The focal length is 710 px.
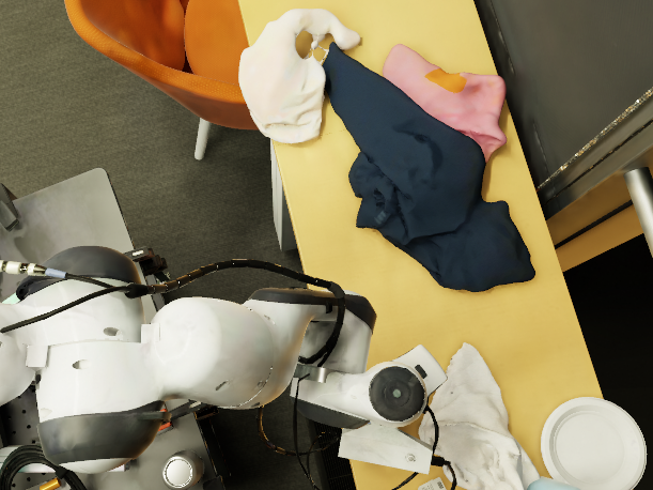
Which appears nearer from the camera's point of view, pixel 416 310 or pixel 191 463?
pixel 191 463

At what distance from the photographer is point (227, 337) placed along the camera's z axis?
66.9cm

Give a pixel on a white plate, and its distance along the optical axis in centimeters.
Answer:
[603, 468], 130.0 centimeters

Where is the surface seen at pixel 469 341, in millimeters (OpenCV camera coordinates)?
(253, 175, 1335)

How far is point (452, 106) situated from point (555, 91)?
177 mm

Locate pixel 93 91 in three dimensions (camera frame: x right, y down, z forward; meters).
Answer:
(-0.742, -0.489, 2.191)

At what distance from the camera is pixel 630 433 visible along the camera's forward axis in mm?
1305

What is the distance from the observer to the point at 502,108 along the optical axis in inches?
56.73

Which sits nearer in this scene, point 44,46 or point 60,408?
point 60,408

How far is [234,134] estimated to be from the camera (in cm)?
218.6

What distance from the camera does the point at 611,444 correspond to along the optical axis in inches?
51.56

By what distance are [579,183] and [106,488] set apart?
96.7cm

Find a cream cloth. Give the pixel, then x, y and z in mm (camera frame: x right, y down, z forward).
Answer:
[289,103], at (-75, -269, 1360)

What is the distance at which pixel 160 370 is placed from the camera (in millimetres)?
655

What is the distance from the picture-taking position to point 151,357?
0.656 metres

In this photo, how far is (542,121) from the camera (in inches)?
56.52

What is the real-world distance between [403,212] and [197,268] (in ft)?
3.044

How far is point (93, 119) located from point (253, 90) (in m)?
1.006

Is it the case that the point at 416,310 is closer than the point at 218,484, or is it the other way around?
the point at 218,484

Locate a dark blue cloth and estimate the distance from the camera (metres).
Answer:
(404,189), 1.326 metres
